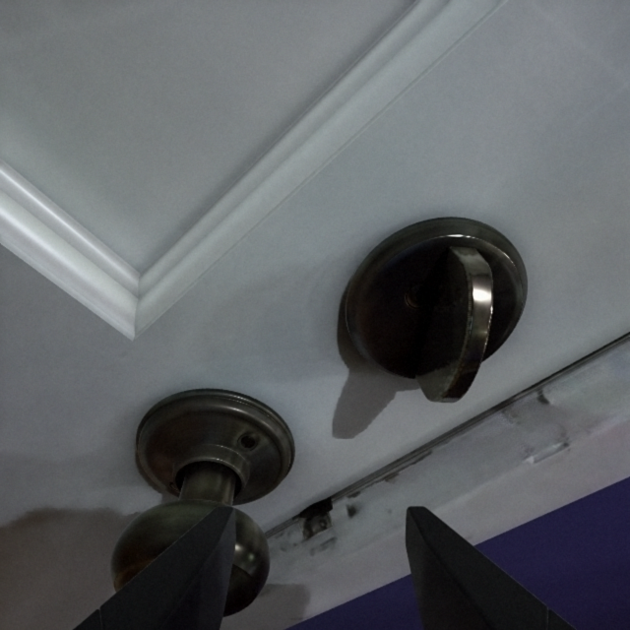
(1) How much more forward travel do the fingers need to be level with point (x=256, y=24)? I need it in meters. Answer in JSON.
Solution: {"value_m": 0.041}
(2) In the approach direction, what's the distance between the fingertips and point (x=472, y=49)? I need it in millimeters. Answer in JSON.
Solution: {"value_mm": 29}
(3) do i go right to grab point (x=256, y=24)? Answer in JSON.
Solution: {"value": false}
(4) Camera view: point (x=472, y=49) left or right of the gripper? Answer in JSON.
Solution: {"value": "right"}
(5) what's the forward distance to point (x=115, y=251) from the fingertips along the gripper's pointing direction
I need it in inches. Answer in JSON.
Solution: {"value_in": 2.5}
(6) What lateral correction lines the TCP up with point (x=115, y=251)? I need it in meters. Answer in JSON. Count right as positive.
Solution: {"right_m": -0.076}
